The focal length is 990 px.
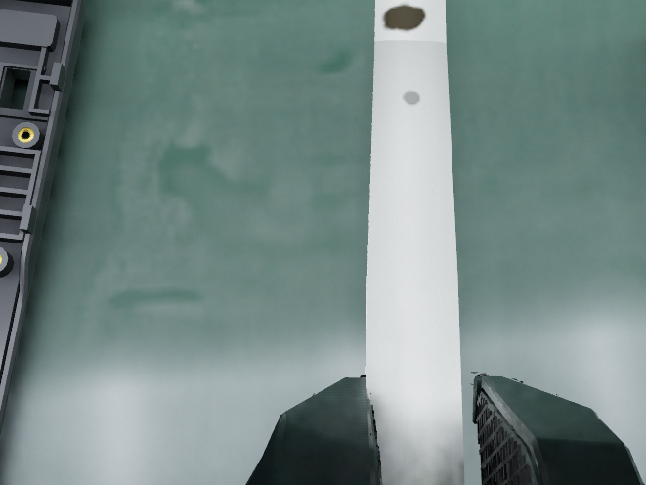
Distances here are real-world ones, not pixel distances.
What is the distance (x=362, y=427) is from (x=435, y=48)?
2.08 inches

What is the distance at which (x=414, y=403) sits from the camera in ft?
0.32

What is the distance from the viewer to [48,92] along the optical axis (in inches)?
6.17

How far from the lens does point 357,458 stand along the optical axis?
7.3cm

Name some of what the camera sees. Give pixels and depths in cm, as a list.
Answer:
- silver metal tweezers (400, 202): 10.7 cm

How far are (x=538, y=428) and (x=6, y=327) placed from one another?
0.311ft

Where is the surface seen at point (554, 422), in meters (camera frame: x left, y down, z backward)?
(-0.019, 0.015, -0.080)

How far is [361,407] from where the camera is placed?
88mm

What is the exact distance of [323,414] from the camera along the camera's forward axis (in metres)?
0.09

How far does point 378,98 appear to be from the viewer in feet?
0.37

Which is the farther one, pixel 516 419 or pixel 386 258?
pixel 386 258

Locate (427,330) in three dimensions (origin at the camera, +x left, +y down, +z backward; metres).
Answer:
(-0.011, 0.009, -0.100)

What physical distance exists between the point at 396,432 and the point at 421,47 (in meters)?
0.05

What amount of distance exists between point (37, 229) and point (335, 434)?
0.09 meters

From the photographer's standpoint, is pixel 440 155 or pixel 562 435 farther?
pixel 440 155

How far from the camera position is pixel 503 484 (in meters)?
0.09

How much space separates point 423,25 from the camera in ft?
0.38

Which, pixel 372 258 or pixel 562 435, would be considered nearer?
pixel 562 435
